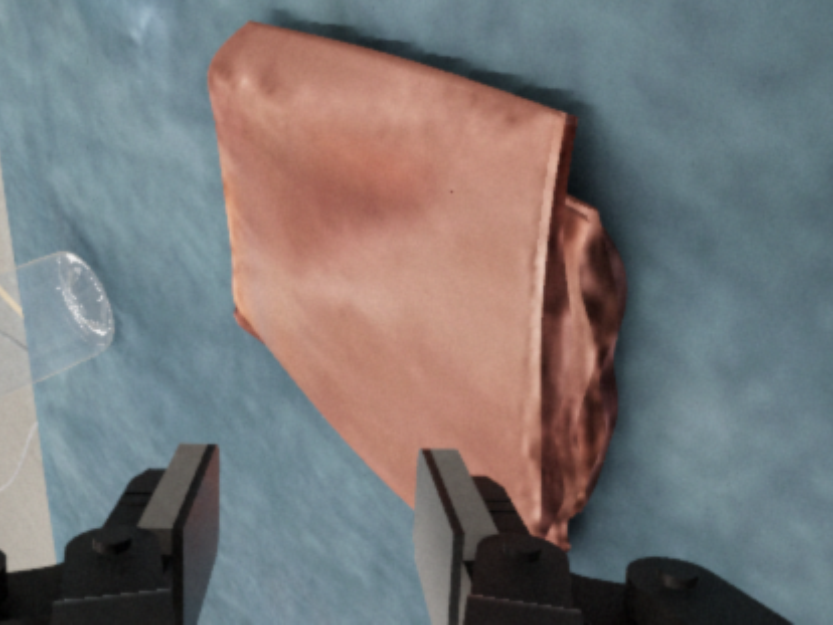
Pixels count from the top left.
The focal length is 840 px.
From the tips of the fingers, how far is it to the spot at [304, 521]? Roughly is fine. 22 centimetres
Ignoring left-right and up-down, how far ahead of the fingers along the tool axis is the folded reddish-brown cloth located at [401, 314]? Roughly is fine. 7 centimetres
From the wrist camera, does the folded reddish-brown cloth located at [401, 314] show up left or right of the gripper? Right
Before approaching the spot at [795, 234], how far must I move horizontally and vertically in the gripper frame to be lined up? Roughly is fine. Right by 10 centimetres and up by 5 centimetres
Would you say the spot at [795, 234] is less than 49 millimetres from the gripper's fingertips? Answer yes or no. No
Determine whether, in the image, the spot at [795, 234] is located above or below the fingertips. Above
